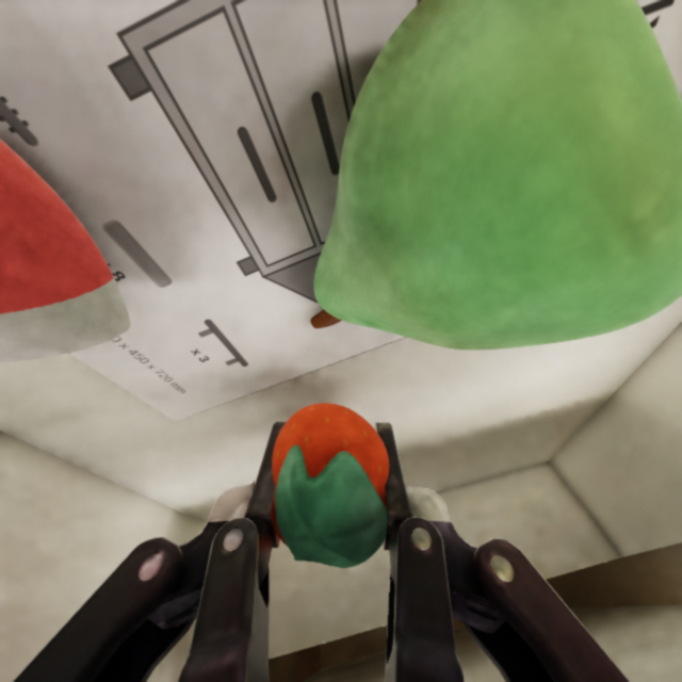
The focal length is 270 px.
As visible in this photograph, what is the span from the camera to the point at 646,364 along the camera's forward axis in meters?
0.191

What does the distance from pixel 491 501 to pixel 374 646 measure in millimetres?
501

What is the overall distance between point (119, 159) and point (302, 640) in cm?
36.9

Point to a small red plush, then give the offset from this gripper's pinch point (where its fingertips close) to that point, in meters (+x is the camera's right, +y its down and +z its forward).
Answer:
(322, 515), offset (-0.002, 0.007, -0.042)

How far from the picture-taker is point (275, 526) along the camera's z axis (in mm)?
84

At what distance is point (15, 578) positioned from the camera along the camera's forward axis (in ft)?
0.363

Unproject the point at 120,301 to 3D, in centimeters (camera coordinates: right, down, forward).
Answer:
(-5.1, -0.9, 6.1)

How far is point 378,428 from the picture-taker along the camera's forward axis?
0.105 metres

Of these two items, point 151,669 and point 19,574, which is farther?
point 19,574

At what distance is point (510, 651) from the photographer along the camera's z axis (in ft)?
0.222

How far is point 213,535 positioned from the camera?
0.248 feet

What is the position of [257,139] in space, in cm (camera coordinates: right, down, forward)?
(-2.1, -5.0, 6.6)

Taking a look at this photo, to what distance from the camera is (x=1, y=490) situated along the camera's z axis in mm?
113

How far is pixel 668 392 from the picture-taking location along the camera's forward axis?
0.596ft

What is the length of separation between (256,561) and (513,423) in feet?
0.746

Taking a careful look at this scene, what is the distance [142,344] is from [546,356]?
0.210 metres

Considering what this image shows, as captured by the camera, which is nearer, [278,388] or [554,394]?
[278,388]

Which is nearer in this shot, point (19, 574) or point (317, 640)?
point (19, 574)
